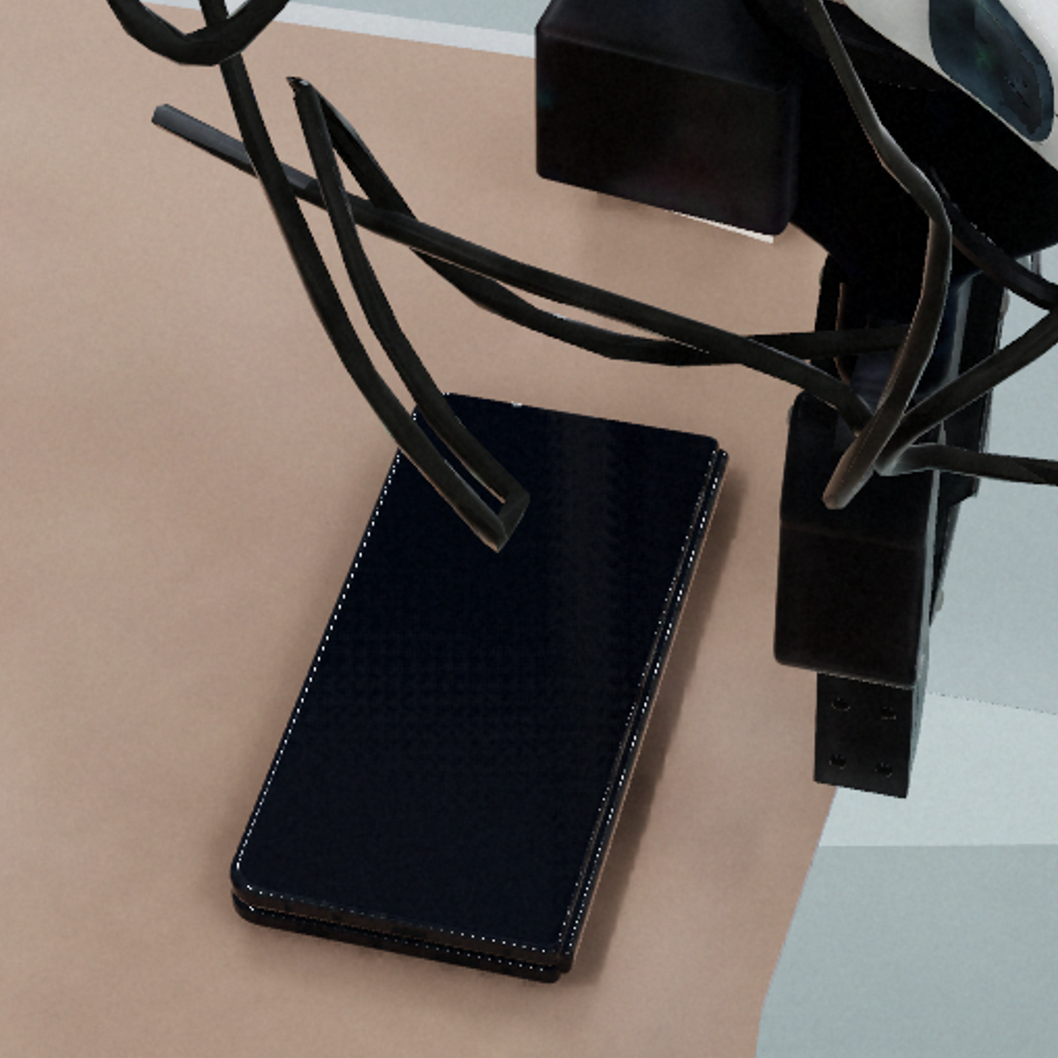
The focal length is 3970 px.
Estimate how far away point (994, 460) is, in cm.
69.9
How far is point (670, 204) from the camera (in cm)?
72.8
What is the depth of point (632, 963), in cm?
82.2
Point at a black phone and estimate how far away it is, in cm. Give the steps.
Position in the image: (437, 749)
Edges: (324, 631), (646, 731)
Size in the image = sqrt((646 - 324)**2 + (731 - 631)**2) = 337 px
True size ~ 7.5 cm
Depth = focal length * true size / size in the image = 3970 * 7.5 / 337 = 88.4 cm
